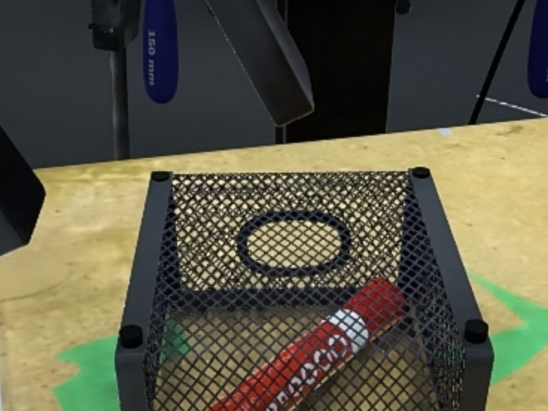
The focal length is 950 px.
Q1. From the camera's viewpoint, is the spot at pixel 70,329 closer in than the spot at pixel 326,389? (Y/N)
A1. N

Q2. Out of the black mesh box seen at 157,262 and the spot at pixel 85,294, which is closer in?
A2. The black mesh box seen at 157,262

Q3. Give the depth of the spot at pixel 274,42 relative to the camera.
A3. 0.16 m

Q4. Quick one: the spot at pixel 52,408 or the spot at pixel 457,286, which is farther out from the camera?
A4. The spot at pixel 52,408

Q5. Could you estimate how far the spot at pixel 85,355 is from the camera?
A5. 0.34 m

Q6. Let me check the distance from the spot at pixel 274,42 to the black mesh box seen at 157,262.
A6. 0.14 m

